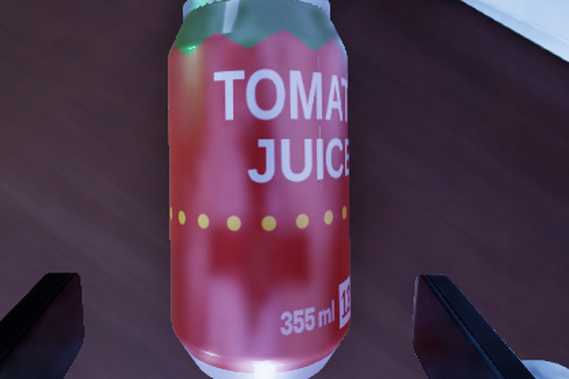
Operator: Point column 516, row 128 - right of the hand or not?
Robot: Yes
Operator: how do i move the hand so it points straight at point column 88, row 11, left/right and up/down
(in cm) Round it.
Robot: 7 cm to the left, 8 cm up
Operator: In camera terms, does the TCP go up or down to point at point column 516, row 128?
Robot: Up
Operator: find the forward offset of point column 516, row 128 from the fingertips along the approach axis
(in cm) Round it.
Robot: Roughly 7 cm
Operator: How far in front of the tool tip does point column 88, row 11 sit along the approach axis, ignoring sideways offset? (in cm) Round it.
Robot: Roughly 9 cm
